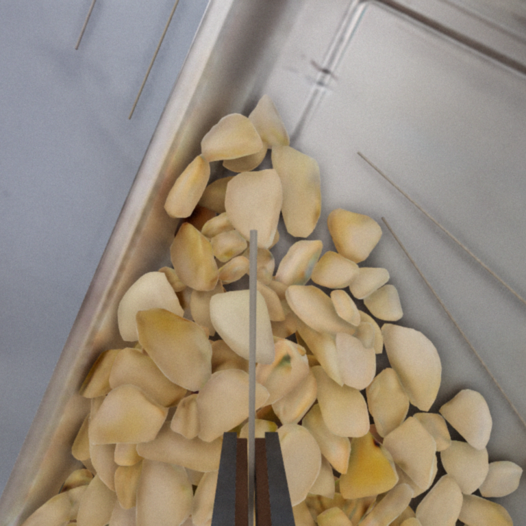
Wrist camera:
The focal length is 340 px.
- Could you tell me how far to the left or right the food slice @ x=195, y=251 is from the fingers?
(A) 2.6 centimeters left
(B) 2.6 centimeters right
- (A) 2.6 centimeters left
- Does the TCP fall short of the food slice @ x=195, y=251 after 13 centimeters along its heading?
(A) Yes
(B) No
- (B) No
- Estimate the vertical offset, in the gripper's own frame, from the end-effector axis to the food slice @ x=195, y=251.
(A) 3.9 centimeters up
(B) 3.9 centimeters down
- (A) 3.9 centimeters up
